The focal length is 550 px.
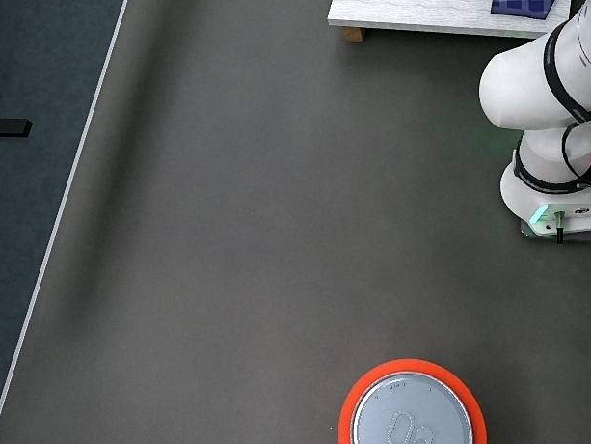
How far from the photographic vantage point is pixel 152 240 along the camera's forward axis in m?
1.167

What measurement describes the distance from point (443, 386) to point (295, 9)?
0.934 m

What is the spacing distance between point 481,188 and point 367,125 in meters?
0.268

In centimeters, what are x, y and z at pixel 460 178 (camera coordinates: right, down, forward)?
(32.0, -8.5, 104.9)

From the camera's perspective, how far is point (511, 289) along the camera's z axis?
3.129 feet

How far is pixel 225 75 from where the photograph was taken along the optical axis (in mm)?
1274

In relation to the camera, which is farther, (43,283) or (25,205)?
(25,205)

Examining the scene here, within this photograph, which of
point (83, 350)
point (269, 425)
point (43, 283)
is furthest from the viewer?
point (43, 283)

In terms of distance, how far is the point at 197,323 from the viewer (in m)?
1.077

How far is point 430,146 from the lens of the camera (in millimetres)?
1087

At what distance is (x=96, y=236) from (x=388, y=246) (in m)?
0.629

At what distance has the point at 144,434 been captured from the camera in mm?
1026

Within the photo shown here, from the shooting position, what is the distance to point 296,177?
3.729 feet

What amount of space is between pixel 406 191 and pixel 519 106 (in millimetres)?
420

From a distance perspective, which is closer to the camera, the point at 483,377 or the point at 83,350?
the point at 483,377

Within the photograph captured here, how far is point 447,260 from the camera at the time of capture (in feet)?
3.279

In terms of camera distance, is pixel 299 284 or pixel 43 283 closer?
pixel 299 284

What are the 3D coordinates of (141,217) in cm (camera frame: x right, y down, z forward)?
(-33.1, -0.9, 119.4)

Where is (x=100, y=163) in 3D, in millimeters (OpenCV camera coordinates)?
(-444, -133, 1271)

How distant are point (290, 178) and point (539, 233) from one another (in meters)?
0.493

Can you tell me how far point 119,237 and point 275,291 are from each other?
0.376 meters

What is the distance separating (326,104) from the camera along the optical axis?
1.180m

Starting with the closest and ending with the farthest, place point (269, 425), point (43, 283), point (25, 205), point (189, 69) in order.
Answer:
point (269, 425)
point (43, 283)
point (189, 69)
point (25, 205)
